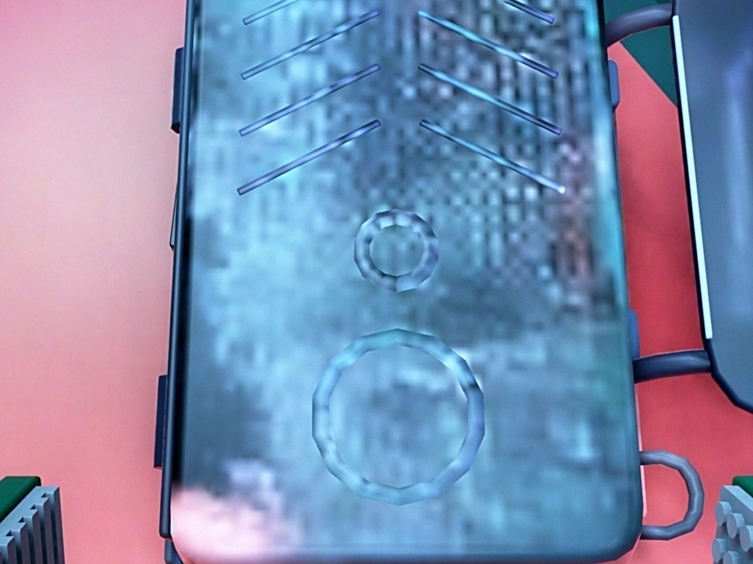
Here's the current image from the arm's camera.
(1) Can you tell how far the surface at column 536, row 461 is from the camera?
Solution: 0.152 meters
(2) Which way and how far, horizontally and vertically, to line the fingers up with the surface at column 460, row 44?
Solution: right 0.015 meters, up 0.073 meters
(3) Compute the x-y correction (gripper frame, no approach) needed to point the gripper at the surface at column 536, row 461.
Solution: right 0.025 meters, up 0.005 meters
(4) How far forward along the gripper's axis does the surface at column 460, row 44 sit relative to the gripper's fingertips?
Solution: 0.048 meters
